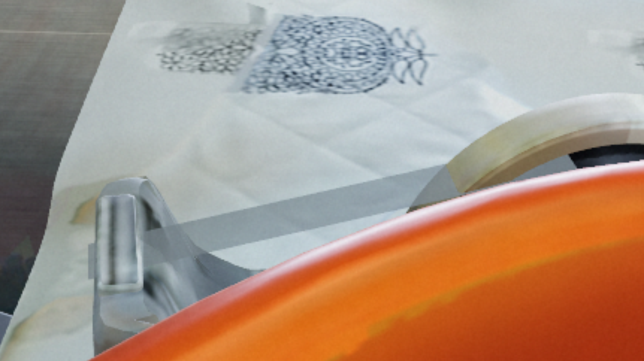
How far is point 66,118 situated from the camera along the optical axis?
78.33 inches

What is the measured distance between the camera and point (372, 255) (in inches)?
7.06

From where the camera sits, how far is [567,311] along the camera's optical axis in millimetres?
198

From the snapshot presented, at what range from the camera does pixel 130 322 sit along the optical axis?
0.21 m

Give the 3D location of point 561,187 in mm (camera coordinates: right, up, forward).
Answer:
(39, -1, 198)

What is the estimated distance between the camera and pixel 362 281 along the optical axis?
0.18 m

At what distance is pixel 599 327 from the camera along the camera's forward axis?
20.3 cm

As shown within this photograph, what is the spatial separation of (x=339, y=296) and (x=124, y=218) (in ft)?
0.25

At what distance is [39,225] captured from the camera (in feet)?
5.62

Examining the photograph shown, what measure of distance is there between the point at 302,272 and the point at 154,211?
7.7 centimetres

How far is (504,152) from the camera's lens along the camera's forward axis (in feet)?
0.75

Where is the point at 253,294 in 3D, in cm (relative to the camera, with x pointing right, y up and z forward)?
(-1.0, -1.6, 17.0)

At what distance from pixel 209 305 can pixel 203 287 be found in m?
0.09

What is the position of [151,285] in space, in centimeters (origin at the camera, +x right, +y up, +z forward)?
(-3.2, -2.0, 22.2)

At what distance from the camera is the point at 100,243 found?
228 millimetres

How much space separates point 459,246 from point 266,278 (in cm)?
3.1

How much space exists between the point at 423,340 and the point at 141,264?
0.211ft
